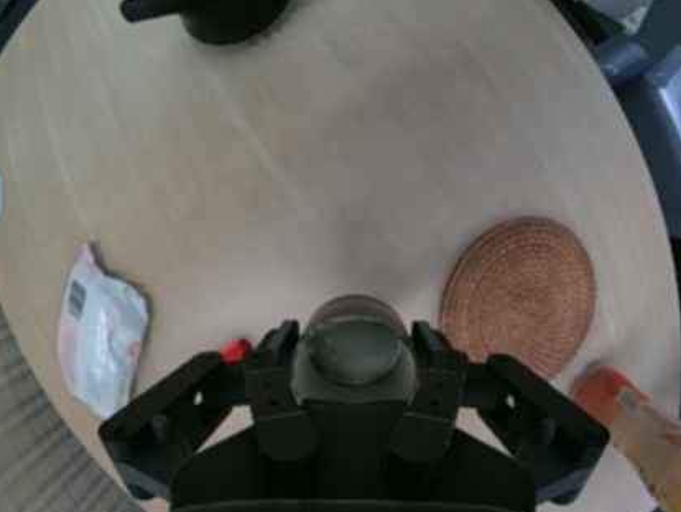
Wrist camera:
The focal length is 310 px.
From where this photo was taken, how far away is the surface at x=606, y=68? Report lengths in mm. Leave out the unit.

277

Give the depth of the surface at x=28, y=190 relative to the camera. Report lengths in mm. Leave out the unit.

229

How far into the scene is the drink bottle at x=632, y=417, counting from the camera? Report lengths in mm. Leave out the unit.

144

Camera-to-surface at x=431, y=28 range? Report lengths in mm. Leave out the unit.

196

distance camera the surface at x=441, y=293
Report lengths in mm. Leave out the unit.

224

